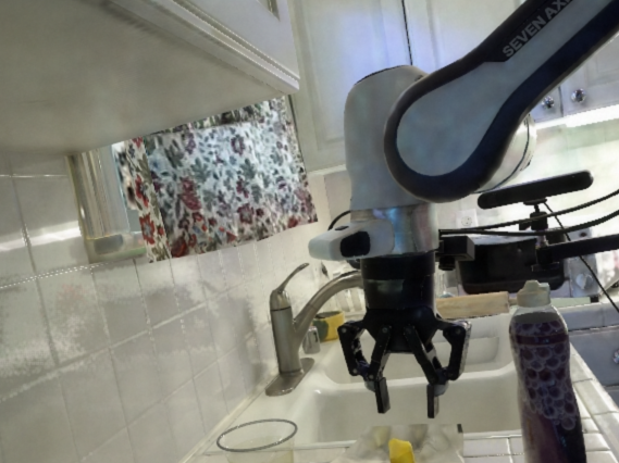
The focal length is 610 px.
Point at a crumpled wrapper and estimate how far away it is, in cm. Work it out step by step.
Position in the image: (432, 450)
Endpoints: (344, 451), (463, 451)
Size in the image = 463 − 344 = 119 px
Actual size ≈ 16.0 cm
Depth = focal length × actual size ÷ size in the image = 610 × 16.0 ÷ 119 = 82.0 cm
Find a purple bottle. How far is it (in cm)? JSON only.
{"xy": [548, 458], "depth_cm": 57.5}
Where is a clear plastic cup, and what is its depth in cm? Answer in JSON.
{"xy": [259, 449], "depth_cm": 65.7}
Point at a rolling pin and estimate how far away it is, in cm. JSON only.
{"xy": [474, 304], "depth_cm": 160.4}
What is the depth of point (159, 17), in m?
0.37
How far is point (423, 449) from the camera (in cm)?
81.1
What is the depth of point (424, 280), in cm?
61.9
